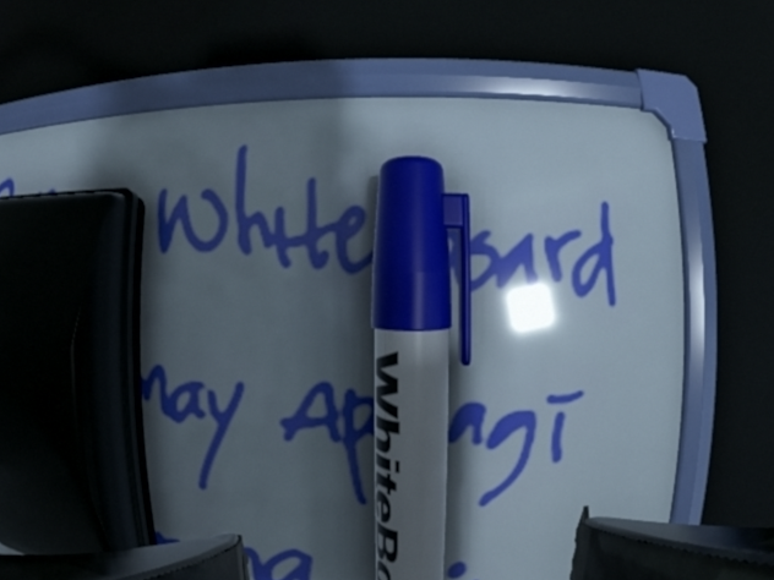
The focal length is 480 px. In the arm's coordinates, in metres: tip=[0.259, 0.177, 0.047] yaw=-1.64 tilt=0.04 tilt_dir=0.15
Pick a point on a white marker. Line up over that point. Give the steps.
White marker: at (425, 367)
Where the gripper would land: (409, 491)
Error right in the image ≈ 0.004 m
Error up in the image ≈ 0.027 m
Image right, in the arm's axes = (cos(yaw), sin(yaw)) = (cos(-1.64), sin(-1.64)) = (-0.069, -0.998)
Image up, in the arm's axes = (-sin(yaw), cos(yaw)) = (0.998, -0.069)
Move = error right × image right + error up × image up = 0.004 × (-0.069, -0.998) + 0.027 × (0.998, -0.069) = (0.027, -0.006) m
Target = tip + move = (0.259, 0.177) + (0.027, -0.006) = (0.286, 0.171) m
Length of the move = √(0.027² + (-0.006)²) = 0.028 m
Lined up before the move (within 0.02 m)? 0.028 ≥ 0.02, so no
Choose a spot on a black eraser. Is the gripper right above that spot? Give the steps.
Black eraser: at (38, 450)
Where the gripper would land: (409, 491)
Error right in the image ≈ -0.087 m
Error up in the image ≈ 0.003 m
Image right, in the arm's axes = (cos(yaw), sin(yaw)) = (cos(-1.64), sin(-1.64)) = (-0.069, -0.998)
Image up, in the arm's axes = (-sin(yaw), cos(yaw)) = (0.998, -0.069)
Move = error right × image right + error up × image up = -0.087 × (-0.069, -0.998) + 0.003 × (0.998, -0.069) = (0.009, 0.087) m
Target = tip + move = (0.259, 0.177) + (0.009, 0.087) = (0.268, 0.264) m
Length of the move = √(0.009² + 0.087²) = 0.087 m
Lined up (within 0.02 m)? 0.087 ≥ 0.02, so no
